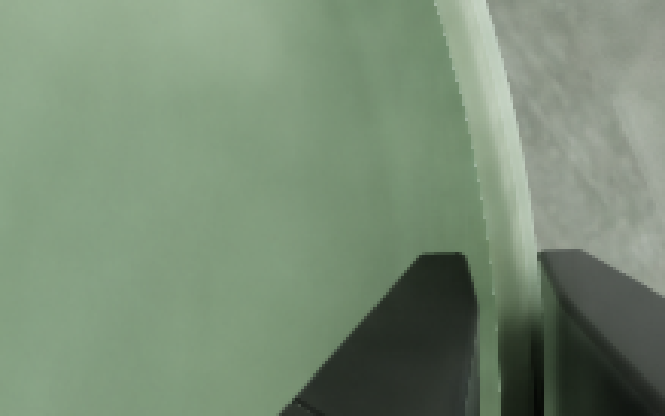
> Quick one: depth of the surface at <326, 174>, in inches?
5.2
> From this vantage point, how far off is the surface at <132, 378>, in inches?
6.3
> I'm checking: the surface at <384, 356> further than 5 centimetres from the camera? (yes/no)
yes
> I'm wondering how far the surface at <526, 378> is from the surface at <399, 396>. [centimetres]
2.1
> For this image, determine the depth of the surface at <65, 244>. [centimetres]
16.3
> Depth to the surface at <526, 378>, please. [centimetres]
9.4
